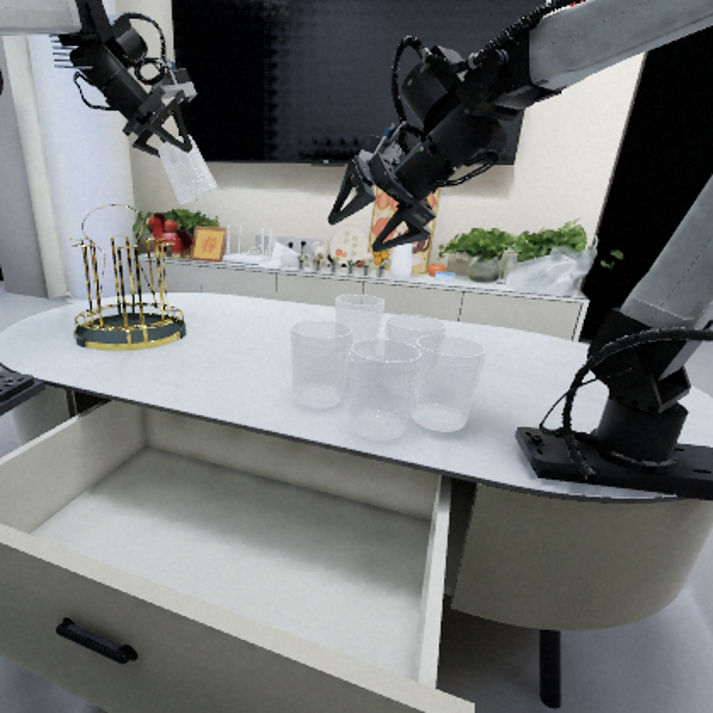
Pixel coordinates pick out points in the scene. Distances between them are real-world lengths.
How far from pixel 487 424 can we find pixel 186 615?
40.9cm

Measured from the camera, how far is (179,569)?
1.633 ft

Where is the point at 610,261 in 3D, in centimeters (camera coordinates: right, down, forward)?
(107.1, -41.3, 216.9)

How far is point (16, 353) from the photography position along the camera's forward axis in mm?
651

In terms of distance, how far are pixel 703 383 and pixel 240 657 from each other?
2105 mm

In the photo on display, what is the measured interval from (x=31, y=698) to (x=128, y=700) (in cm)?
32.9

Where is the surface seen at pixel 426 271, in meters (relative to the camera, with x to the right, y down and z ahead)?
(0.313, -0.417, 2.293)

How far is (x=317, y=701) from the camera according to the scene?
28.9cm

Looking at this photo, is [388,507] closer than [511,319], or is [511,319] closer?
[388,507]

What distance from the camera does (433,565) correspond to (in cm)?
41.0

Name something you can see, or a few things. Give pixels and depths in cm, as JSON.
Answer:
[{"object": "table drawer", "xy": [279, 594], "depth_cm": 48.8}, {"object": "cup rack", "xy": [113, 336], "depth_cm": 75.8}, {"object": "clear cup", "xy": [451, 390], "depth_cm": 52.5}]

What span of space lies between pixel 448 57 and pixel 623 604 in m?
0.648

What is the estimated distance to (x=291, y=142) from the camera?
7.225 feet

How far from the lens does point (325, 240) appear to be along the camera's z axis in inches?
95.41

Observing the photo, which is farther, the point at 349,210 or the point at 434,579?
the point at 349,210

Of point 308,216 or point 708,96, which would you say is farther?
point 308,216

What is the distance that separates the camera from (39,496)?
518 millimetres

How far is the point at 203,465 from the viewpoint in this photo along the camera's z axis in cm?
69.4
